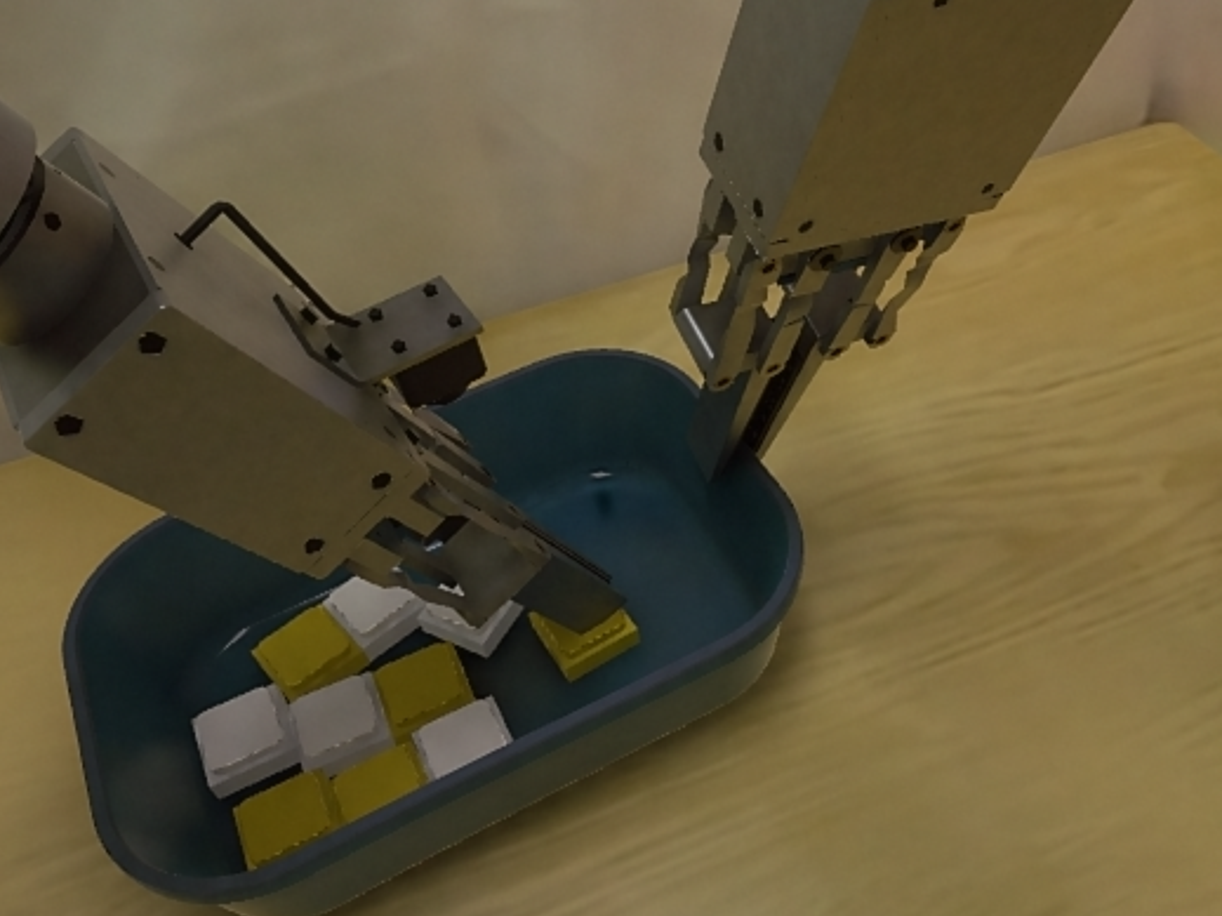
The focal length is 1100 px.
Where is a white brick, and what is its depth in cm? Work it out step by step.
Position in the image: (227, 752)
Endpoints: (229, 701), (263, 779)
Apparent size = sqrt((263 - 229)^2 + (779 - 701)^2) = 85 px
Physical size ≈ 3.1 cm
Distance from the camera = focal length * physical size / apparent size = 1100 * 3.1 / 85 = 40.1 cm
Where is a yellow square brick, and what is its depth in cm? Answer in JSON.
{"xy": [606, 639], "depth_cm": 41.6}
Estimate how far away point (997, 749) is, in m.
0.39
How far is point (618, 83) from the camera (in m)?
0.49
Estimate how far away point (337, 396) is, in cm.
25.9
